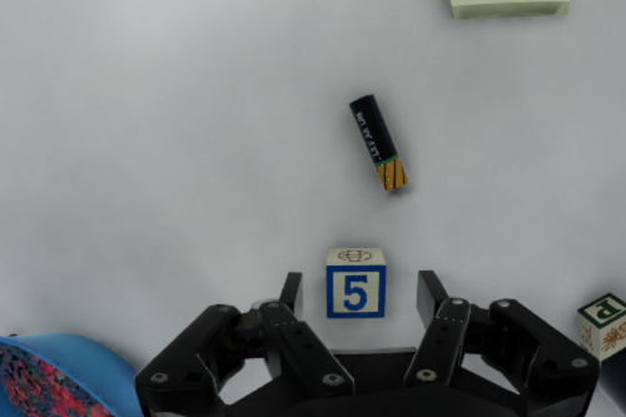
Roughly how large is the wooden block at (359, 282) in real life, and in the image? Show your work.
Real size: about 2.9 cm
Opposite edges: (326, 282), (385, 282)
Apparent size = 385 - 326 = 59 px
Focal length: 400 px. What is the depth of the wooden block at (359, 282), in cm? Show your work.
Distance from the camera = focal length * real size / apparent size = 400 * 2.9 / 59 = 19.7 cm
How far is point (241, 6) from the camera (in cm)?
20.5
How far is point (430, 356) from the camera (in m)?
0.10
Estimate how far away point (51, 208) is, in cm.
21.5
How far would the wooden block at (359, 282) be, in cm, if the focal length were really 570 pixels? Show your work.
Distance from the camera = focal length * real size / apparent size = 570 * 2.9 / 59 = 28.0 cm
